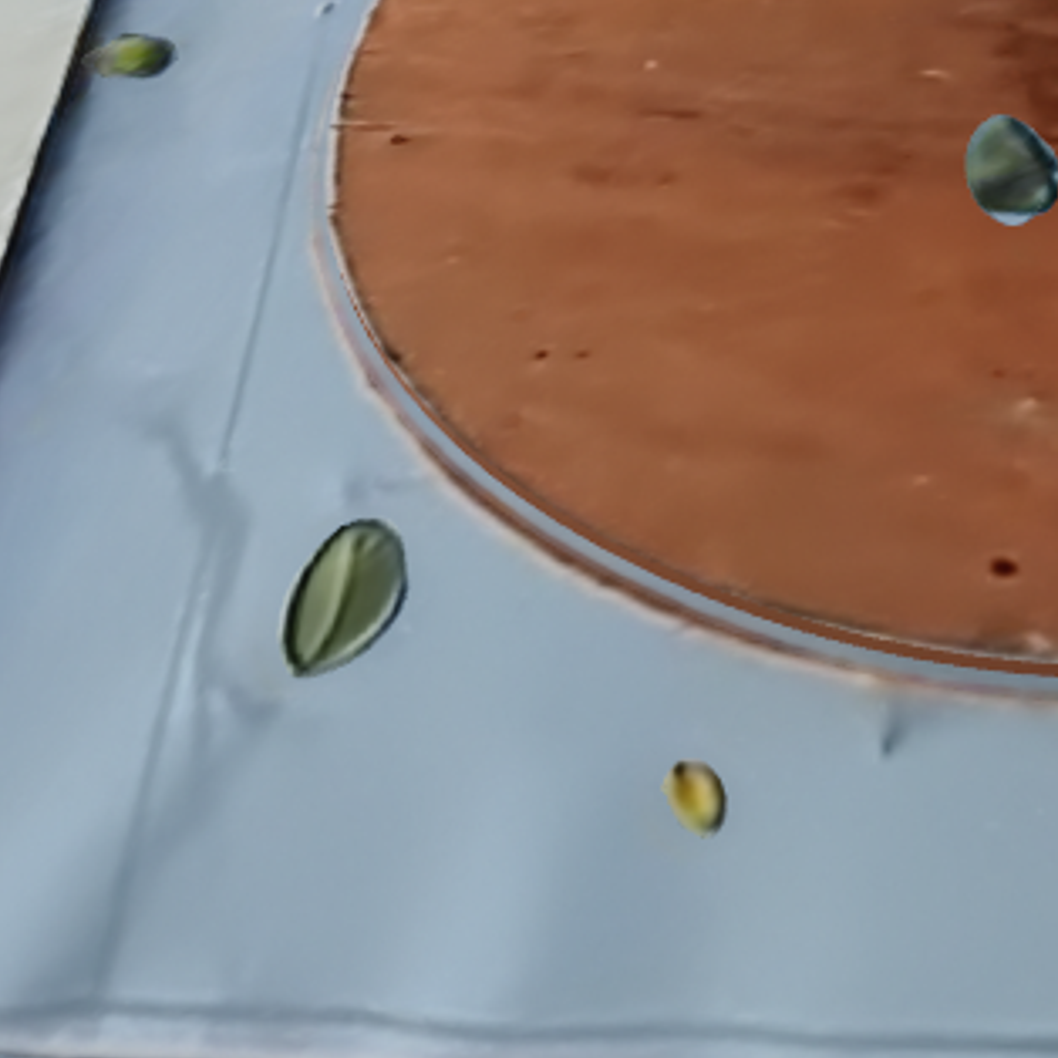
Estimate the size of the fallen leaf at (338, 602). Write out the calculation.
Real span ~ 5.5 cm
Edges: (283, 658), (403, 537)
Apparent span = sqrt((403 - 283)**2 + (658 - 537)**2) = 170 px
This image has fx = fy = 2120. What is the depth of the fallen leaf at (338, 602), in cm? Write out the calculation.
Distance from the camera = focal length * real span / apparent span = 2120 * 5.5 / 170 = 68.6 cm
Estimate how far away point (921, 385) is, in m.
0.657
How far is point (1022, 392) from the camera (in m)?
0.647
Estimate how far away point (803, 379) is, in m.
0.669
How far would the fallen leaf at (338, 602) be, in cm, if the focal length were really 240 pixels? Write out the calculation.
Distance from the camera = focal length * real span / apparent span = 240 * 5.5 / 170 = 7.8 cm
